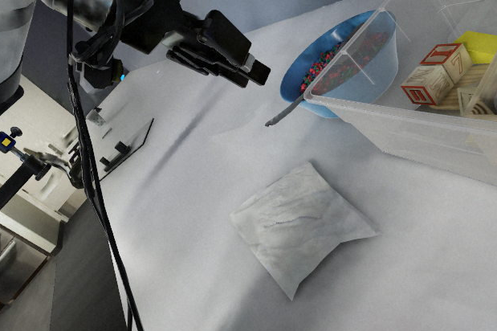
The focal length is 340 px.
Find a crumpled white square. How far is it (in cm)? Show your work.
Location: (287, 234)
Edge pixels: (258, 258), (342, 196)
Apparent span = √((342 - 258)² + (258 - 196)²) = 104 px
Physical span ≈ 12.3 cm
Distance from the camera = focal length × physical span / apparent span = 340 × 12.3 / 104 = 40.2 cm
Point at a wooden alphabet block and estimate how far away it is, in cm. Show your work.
Location: (440, 54)
Edge pixels: (433, 47), (464, 75)
Apparent span = √((464 - 433)² + (75 - 47)²) = 42 px
Physical span ≈ 4.3 cm
Distance from the camera = focal length × physical span / apparent span = 340 × 4.3 / 42 = 34.8 cm
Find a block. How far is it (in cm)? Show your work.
Location: (418, 87)
Edge pixels: (413, 70), (442, 99)
Apparent span = √((442 - 413)² + (99 - 70)²) = 41 px
Physical span ≈ 4.3 cm
Distance from the camera = focal length × physical span / apparent span = 340 × 4.3 / 41 = 35.7 cm
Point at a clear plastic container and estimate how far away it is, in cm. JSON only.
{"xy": [376, 57], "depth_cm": 37.0}
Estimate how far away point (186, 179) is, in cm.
73.6
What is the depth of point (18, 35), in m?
0.272
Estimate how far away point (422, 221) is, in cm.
30.3
